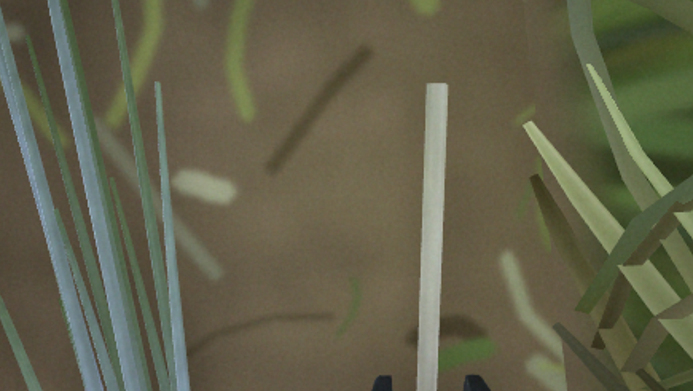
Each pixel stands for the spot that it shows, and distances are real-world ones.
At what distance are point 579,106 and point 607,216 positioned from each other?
0.88 inches

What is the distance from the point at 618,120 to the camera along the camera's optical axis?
8.4 cm

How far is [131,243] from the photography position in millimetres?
123

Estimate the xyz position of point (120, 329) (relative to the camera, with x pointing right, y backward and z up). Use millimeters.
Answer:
(-46, -108, -28)

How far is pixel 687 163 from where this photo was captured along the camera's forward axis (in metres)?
0.07

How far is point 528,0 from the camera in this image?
4.38 inches

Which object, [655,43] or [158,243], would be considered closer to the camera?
[655,43]

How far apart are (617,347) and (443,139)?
0.178 ft

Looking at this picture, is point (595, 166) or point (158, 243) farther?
point (158, 243)

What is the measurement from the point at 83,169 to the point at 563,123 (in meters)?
0.10

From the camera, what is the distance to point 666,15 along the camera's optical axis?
0.07m

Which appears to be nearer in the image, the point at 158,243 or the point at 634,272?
the point at 634,272

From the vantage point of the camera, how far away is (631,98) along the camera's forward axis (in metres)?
0.08

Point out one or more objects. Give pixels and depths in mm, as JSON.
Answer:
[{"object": "long white stalk", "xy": [426, 379], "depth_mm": 120}]

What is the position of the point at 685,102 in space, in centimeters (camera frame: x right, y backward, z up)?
(5.0, -7.3, 1.4)

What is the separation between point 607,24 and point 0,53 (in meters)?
0.11

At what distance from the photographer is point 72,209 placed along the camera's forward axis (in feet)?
0.40

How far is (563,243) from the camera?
0.11 metres
